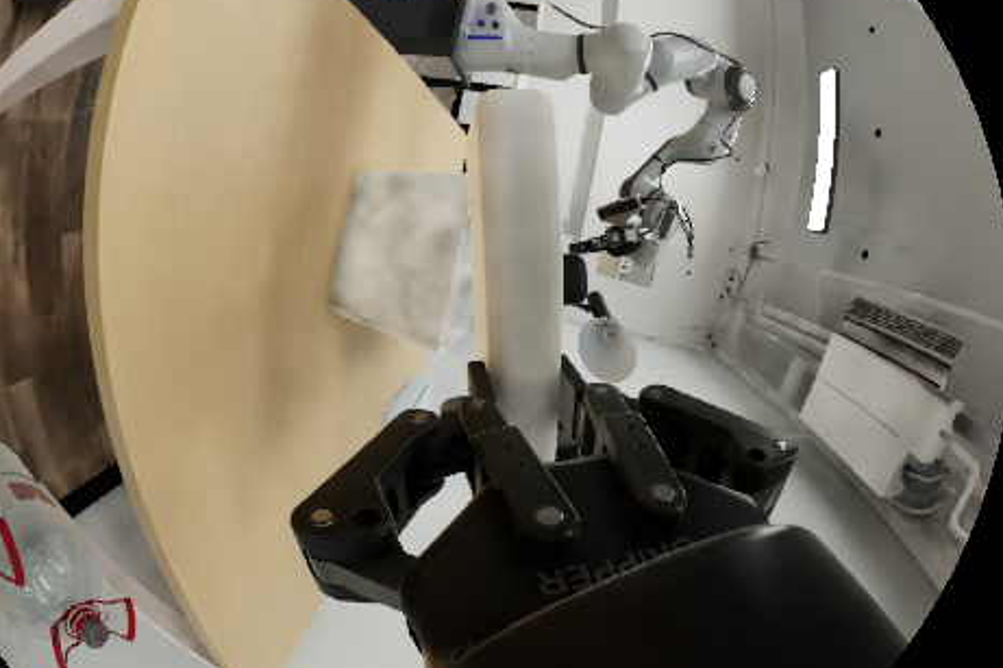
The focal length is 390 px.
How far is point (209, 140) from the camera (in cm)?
21.5
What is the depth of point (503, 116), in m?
0.121
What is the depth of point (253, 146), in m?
0.262
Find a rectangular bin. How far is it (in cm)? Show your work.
Position in the image: (405, 225)
Edges: (402, 171), (402, 339)
Size in the image = 339 - 171 = 168 px
Real size: about 19.9 cm
Distance from the camera = focal length * real size / size in the image = 390 * 19.9 / 168 = 46.2 cm
